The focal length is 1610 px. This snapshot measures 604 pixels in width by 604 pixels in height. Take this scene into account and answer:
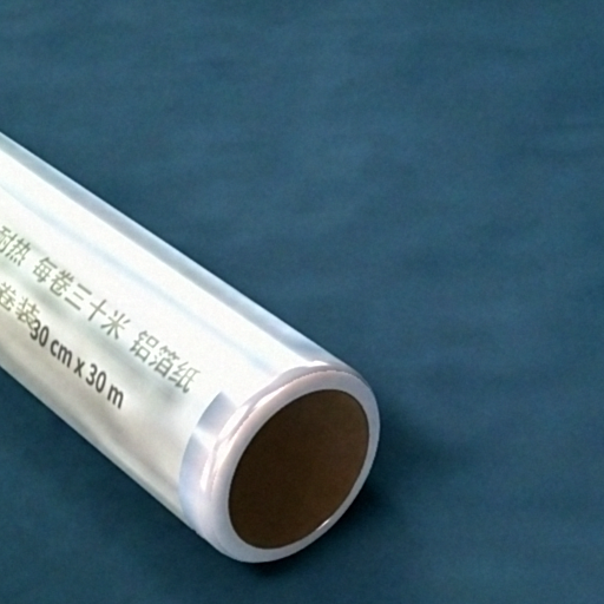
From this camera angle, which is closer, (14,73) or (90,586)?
(90,586)

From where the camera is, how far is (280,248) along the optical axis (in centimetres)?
35.2

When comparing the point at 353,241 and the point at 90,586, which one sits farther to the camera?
the point at 353,241

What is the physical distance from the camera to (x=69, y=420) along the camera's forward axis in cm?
29.6

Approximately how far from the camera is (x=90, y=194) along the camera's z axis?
0.324 metres

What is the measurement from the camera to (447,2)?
42.2cm

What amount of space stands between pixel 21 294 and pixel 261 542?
6.6 cm

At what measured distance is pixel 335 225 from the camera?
0.355m

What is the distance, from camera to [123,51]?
0.430m

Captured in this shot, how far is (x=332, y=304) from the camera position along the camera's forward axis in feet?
1.095

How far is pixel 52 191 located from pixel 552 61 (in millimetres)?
137

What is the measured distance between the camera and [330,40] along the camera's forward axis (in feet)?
1.367

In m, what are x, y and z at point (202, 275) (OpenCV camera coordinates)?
(-0.018, -0.005, 0.293)

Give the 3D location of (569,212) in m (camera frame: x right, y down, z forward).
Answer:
(0.057, -0.019, 0.345)

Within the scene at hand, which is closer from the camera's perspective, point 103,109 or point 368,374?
point 368,374

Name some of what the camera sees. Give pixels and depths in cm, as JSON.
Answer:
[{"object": "shiny silvery roll", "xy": [297, 437], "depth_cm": 29.4}]

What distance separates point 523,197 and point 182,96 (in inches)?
3.95
